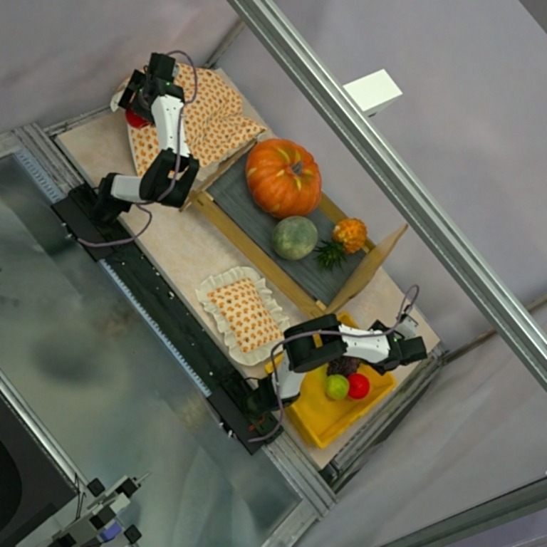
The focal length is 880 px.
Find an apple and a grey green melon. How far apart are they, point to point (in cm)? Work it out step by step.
Apple: at (362, 382), depth ~ 238.7 cm
Grey green melon: at (297, 236), depth ~ 236.1 cm
Difference across the image ~ 42.9 cm
Depth difference = 238.7 - 236.1 = 2.6 cm
Total distance = sqrt(difference across the image**2 + depth difference**2) = sqrt(42.9**2 + 2.6**2) = 43.0 cm
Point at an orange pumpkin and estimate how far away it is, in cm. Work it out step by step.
Pixel: (275, 186)
Opposite edges: (247, 183), (320, 173)
Span in the image = sqrt((320 - 247)**2 + (183 - 173)**2) = 74 px
Actual span ~ 21.3 cm
Distance from the camera = focal length * actual span / span in the image = 880 * 21.3 / 74 = 253.3 cm
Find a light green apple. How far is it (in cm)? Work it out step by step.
Pixel: (332, 385)
Opposite edges: (336, 374), (336, 399)
Span in the image = 399 - 374 = 25 px
Actual span ~ 6.6 cm
Distance from the camera = focal length * actual span / span in the image = 880 * 6.6 / 25 = 232.3 cm
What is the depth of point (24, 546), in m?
1.76
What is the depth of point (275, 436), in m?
2.21
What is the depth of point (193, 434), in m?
2.10
